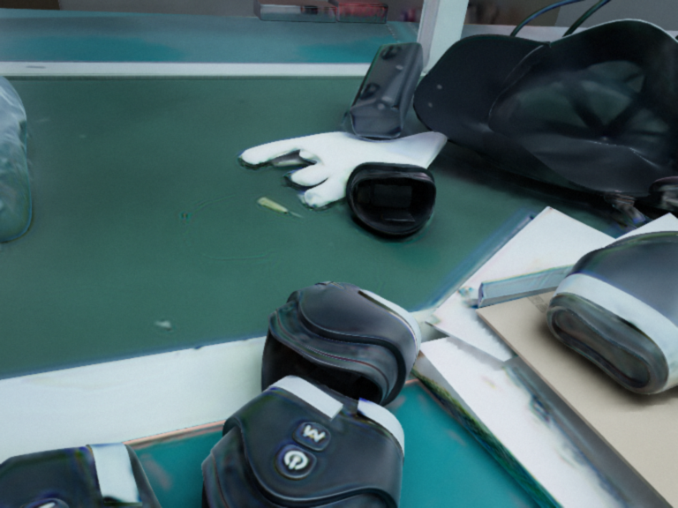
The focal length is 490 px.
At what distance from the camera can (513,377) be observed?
190 mm

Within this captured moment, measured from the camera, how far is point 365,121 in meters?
0.389

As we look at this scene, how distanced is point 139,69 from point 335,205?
331 millimetres

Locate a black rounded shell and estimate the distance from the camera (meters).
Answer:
(408,187), 0.302 meters

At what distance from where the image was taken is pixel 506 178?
382mm

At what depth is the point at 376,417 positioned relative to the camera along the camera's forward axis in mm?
147

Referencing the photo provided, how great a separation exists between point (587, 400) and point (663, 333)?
3.3cm

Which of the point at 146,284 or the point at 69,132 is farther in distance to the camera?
the point at 69,132

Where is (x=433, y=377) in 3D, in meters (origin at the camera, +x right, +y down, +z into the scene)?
(0.037, 0.048, 0.190)

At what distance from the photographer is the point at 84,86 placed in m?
0.473

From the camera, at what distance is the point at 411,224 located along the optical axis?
29.8cm

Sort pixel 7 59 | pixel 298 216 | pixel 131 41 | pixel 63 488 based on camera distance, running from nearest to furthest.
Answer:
pixel 63 488, pixel 298 216, pixel 7 59, pixel 131 41

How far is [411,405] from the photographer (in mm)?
189

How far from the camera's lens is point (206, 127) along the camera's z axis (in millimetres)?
415

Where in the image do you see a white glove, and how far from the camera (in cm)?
(335, 156), 36.2 cm

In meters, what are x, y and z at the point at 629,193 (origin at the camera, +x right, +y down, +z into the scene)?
(0.192, -0.040, 0.325)

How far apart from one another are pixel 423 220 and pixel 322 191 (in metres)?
0.068

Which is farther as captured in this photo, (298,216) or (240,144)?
(240,144)

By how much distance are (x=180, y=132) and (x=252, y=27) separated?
42.3 cm
